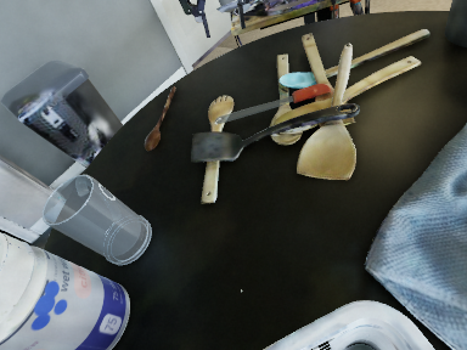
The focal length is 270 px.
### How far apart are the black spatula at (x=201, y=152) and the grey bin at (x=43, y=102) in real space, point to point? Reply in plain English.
Measured in 3D, the distance from the black spatula at (x=201, y=152) to the grey bin at (x=43, y=102) is 116.2cm.

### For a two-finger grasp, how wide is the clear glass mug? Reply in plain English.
Width-wise, the clear glass mug comes in at 8.3cm.

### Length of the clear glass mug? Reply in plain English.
Judging from the image, the clear glass mug is about 16.9cm long.

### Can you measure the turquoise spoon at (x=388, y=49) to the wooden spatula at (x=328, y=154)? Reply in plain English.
The straight-line distance between the turquoise spoon at (x=388, y=49) and the wooden spatula at (x=328, y=154) is 29.4cm.

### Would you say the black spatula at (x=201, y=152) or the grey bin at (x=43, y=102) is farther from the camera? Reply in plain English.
Of the black spatula at (x=201, y=152) and the grey bin at (x=43, y=102), the one farther from the camera is the grey bin.

